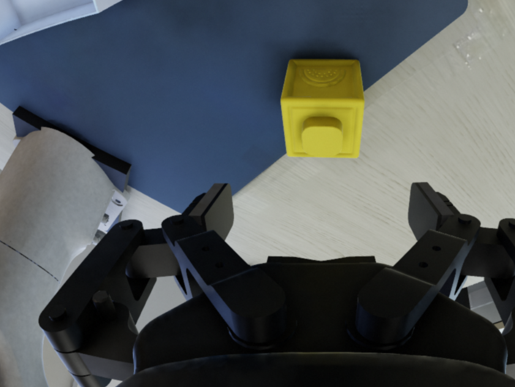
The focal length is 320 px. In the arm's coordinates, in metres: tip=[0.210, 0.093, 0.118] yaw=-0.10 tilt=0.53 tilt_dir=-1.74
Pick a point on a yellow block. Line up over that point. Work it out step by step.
Yellow block: at (324, 94)
Where the gripper would land: (324, 114)
Error right in the image: about 0.000 m
Error up in the image: about 0.008 m
Image right, in the arm's axes = (cos(yaw), sin(yaw)) = (cos(-0.10), sin(-0.10)) = (0.995, -0.100)
Image up, in the arm's axes = (-sin(yaw), cos(yaw)) = (0.100, 0.995)
Move = error right * image right + error up * image up = 0.000 * (0.995, -0.100) + 0.008 * (0.100, 0.995) = (0.001, 0.008) m
New position = tip + move = (0.210, 0.093) + (0.001, 0.008) = (0.211, 0.101) m
Distance to move = sqrt(0.001^2 + 0.008^2) = 0.008 m
Lined up to begin with (within 0.02 m)? 0.008 < 0.02, so yes
